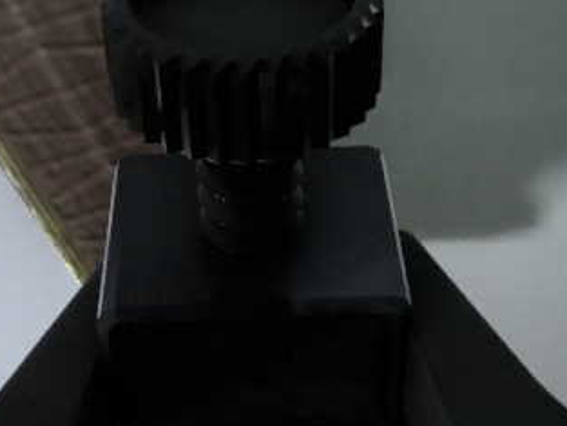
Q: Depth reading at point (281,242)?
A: Point (281,242) sits about 9.2 cm away.
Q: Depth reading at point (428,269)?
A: Point (428,269) sits about 10.0 cm away.
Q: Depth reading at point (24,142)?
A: Point (24,142) sits about 13.9 cm away.
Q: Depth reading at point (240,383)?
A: Point (240,383) sits about 9.3 cm away.
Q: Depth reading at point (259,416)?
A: Point (259,416) sits about 9.6 cm away.
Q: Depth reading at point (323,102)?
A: Point (323,102) sits about 7.7 cm away.
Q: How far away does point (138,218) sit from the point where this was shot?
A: Looks like 9.6 cm.
